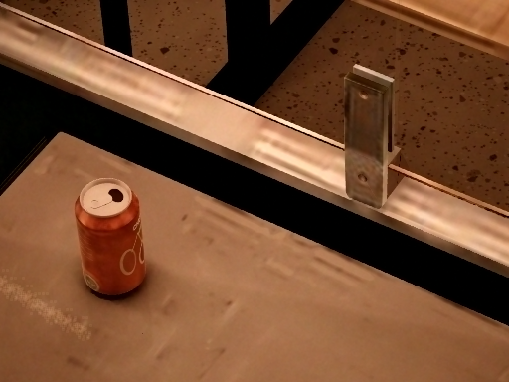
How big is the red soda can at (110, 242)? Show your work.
Physical span ≈ 12.8 cm
Edges: (103, 178), (116, 295)
Span in pixels = sqrt((116 - 103)^2 + (295 - 178)^2) = 118 px
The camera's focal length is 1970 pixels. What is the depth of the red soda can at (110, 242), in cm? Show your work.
Depth = focal length * physical span / span in pixels = 1970 * 12.8 / 118 = 213.7 cm
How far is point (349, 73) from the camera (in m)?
2.101
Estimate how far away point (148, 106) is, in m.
2.339
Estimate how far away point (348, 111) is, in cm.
213.0
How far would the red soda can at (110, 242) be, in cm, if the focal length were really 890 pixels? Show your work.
Depth = focal length * physical span / span in pixels = 890 * 12.8 / 118 = 96.5 cm
